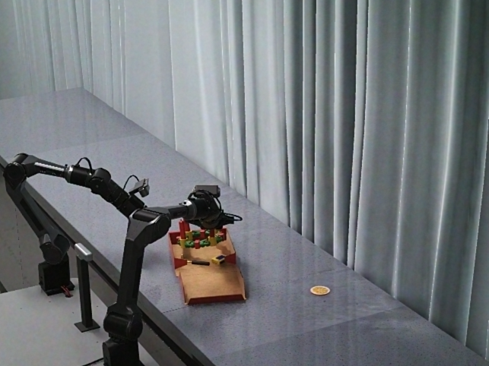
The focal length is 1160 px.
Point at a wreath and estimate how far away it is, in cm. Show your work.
Pixel: (218, 238)
Endpoints: (176, 240), (224, 237)
Span in the image = √((224 − 176)² + (240 − 237)²) = 48 px
Actual span ≈ 14.7 cm
Distance = focal length × actual span / span in the image = 1160 × 14.7 / 48 = 355.2 cm
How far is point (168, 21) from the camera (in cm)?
440.9
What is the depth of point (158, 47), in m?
4.50
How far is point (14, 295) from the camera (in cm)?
362.4
